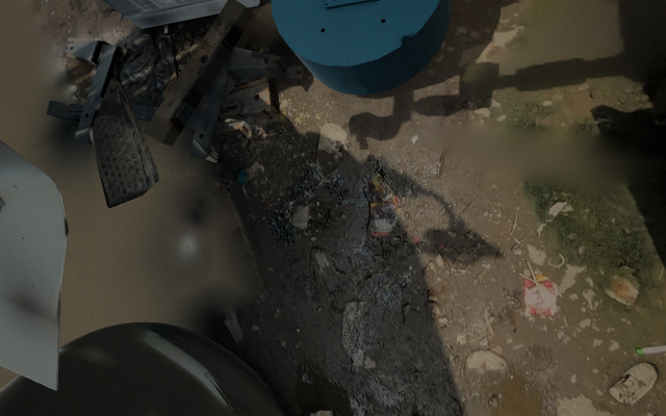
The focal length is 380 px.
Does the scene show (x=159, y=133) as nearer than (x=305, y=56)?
No

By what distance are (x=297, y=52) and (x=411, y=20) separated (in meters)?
0.354

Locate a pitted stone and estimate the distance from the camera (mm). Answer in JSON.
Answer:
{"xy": [638, 384], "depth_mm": 1035}

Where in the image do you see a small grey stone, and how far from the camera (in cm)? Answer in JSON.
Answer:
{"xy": [301, 213], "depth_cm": 140.0}

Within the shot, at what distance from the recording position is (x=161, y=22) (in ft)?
5.598

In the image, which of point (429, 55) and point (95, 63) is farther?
point (95, 63)

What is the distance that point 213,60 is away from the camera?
1.489 m

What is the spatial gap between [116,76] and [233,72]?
0.662 meters

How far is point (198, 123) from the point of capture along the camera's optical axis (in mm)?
1544

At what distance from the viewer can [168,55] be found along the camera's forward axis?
1.685 meters

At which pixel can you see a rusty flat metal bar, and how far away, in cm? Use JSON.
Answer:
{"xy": [215, 46], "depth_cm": 148.6}

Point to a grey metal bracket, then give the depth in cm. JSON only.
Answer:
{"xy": [264, 67], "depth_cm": 145.9}

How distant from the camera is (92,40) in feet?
5.900

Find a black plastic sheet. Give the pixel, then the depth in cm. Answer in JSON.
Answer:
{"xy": [148, 78], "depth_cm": 170.4}

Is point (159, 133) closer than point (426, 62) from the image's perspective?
No

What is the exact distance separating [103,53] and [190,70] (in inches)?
23.22

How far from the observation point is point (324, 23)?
3.828ft

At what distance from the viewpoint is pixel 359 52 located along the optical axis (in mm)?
1121

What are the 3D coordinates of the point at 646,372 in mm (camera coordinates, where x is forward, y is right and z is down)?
(1031, 849, 446)

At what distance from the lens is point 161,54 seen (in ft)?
5.552

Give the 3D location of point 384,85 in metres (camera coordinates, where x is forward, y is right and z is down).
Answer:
(1.278, 0.173, -0.410)

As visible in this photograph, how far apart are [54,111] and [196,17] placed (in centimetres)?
85.0
